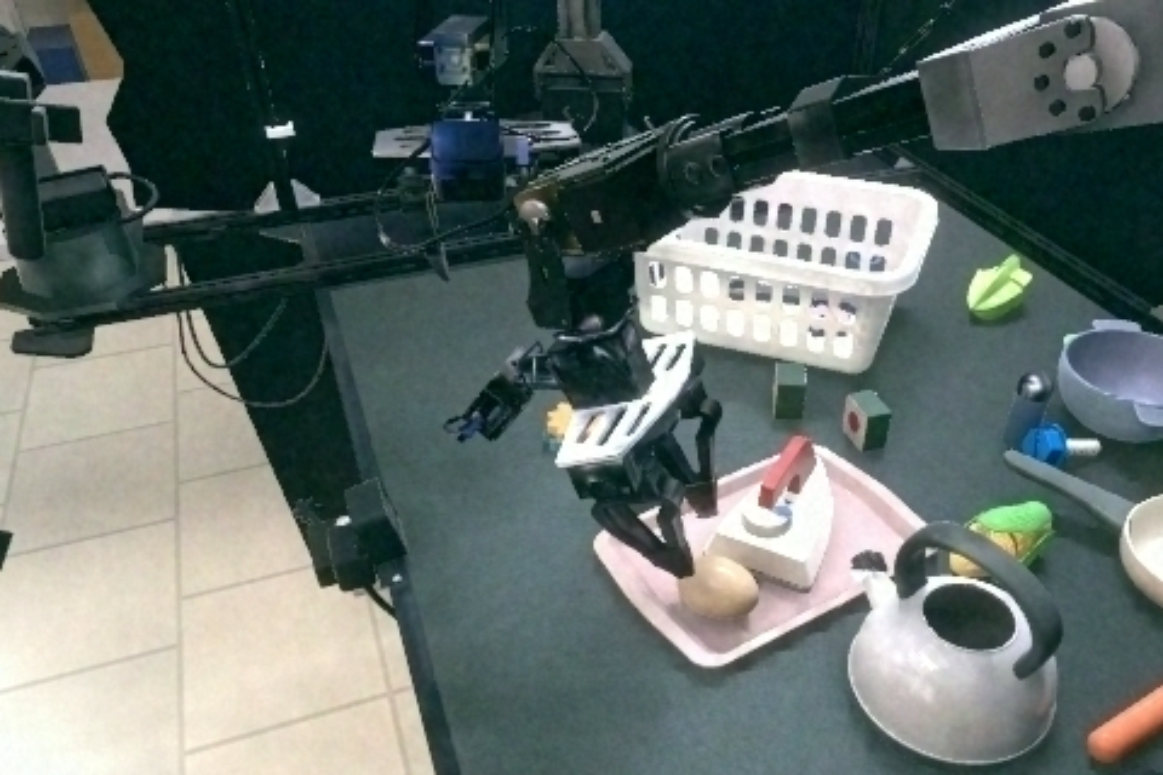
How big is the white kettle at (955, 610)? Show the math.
Real size ≈ 14.4 cm
Edge pixels: (952, 772), (958, 523)
Size in pixels = √((958 − 952)² + (772 − 523)²) = 249 px
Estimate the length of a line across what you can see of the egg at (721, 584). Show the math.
Real size ≈ 4.3 cm
Edge pixels: (695, 611), (741, 565)
Size in pixels = √((741 − 695)² + (611 − 565)²) = 65 px
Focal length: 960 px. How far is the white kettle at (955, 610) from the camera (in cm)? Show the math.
Distance from the camera = focal length × real size / size in pixels = 960 × 14.4 / 249 = 55.5 cm
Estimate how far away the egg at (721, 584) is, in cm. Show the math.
Distance from the camera = focal length × real size / size in pixels = 960 × 4.3 / 65 = 63.5 cm
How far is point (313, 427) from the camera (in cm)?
136.2
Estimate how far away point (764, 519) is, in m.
0.672
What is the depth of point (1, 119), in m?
0.727
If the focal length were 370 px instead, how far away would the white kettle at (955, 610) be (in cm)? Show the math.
Distance from the camera = focal length × real size / size in pixels = 370 × 14.4 / 249 = 21.4 cm
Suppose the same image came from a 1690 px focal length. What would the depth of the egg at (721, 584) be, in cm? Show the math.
Distance from the camera = focal length × real size / size in pixels = 1690 × 4.3 / 65 = 111.8 cm
